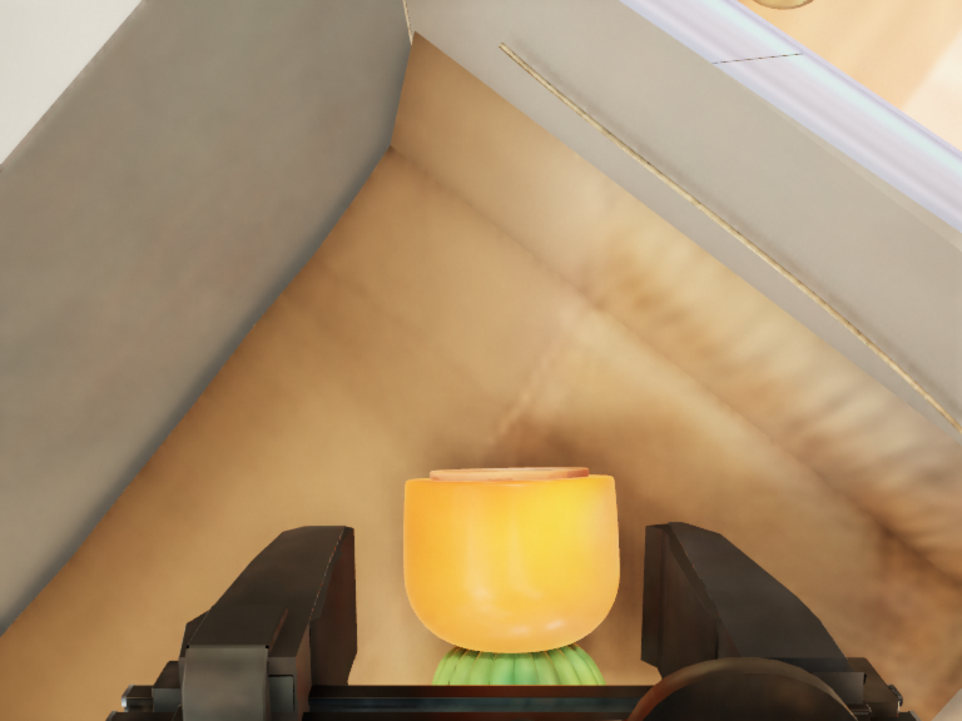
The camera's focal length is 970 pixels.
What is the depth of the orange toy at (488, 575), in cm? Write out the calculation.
Actual span ~ 3.5 cm
Opposite edges: (404, 575), (620, 575)
Apparent span = 620 - 404 = 216 px
Depth = focal length * actual span / apparent span = 970 * 3.5 / 216 = 15.7 cm
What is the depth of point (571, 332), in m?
0.185
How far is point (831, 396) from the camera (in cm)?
16.0
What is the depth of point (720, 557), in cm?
14.4
